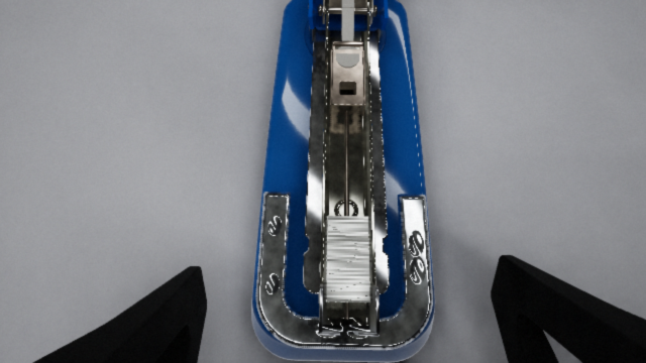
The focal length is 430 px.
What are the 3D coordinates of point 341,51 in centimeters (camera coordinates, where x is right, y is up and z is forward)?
(0.6, 4.2, 13.8)

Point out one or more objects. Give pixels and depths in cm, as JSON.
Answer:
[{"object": "blue stapler", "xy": [359, 108], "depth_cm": 14.1}]

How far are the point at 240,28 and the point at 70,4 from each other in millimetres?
74

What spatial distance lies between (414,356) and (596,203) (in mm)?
86

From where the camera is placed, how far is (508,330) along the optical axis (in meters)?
0.103

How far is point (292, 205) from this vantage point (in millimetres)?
141

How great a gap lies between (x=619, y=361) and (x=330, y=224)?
6.9 centimetres

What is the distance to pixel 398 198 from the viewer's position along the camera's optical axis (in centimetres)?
14.0

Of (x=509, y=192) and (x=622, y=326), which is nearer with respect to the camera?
(x=622, y=326)

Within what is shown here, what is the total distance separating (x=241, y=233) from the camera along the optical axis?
0.151 metres

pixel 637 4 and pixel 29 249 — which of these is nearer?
pixel 29 249

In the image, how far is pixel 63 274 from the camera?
14.7cm

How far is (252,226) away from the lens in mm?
152

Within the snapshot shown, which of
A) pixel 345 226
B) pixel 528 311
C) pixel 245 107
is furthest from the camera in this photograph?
pixel 245 107

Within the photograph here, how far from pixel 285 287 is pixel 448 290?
57 millimetres

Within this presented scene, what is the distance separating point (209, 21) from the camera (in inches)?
7.02

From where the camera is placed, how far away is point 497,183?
0.157 metres

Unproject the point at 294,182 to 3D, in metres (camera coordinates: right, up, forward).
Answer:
(-0.010, 0.000, 0.143)
